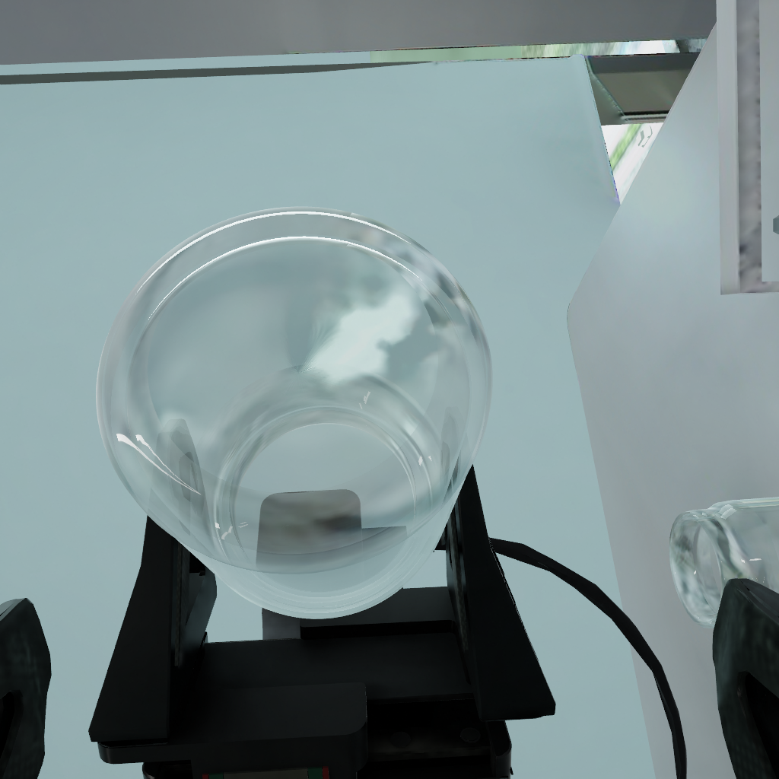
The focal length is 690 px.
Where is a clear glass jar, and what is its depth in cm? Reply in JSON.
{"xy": [298, 362], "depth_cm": 13.6}
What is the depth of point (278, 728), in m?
0.184
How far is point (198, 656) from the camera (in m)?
0.215
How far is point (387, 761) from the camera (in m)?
0.193
